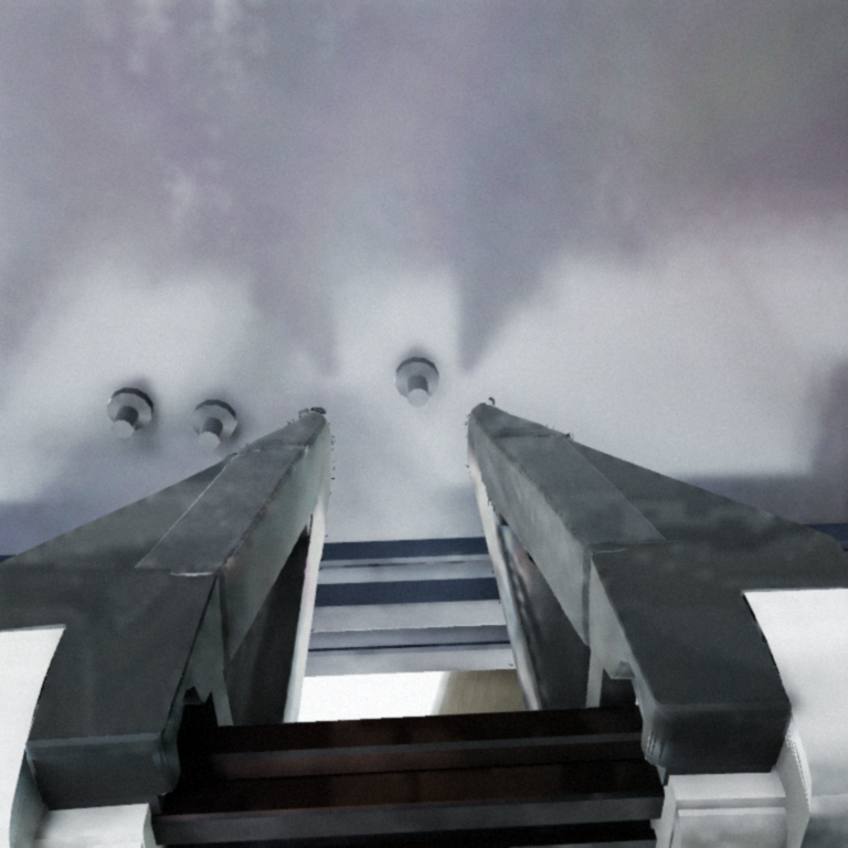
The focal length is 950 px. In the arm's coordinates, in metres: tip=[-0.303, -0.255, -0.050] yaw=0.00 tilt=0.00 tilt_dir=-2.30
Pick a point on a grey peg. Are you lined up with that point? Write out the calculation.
Grey peg: at (414, 387)
Where the gripper would land: (398, 389)
Error right in the picture ≈ 0.003 m
Error up in the picture ≈ 0.005 m
Picture right, in the arm's axes = (cos(yaw), sin(yaw)) = (cos(0.00), sin(0.00)) = (1.000, 0.000)
Picture up, in the arm's axes = (-sin(yaw), cos(yaw)) = (0.000, 1.000)
Move = error right × picture right + error up × picture up = 0.003 × (1.000, 0.000) + 0.005 × (0.000, 1.000) = (0.003, 0.005) m
Target = tip + move = (-0.303, -0.255) + (0.003, 0.005) = (-0.300, -0.250) m
Length of the move = √(0.003² + 0.005²) = 0.006 m
Lined up (within 0.02 m)? 0.006 < 0.02, so yes
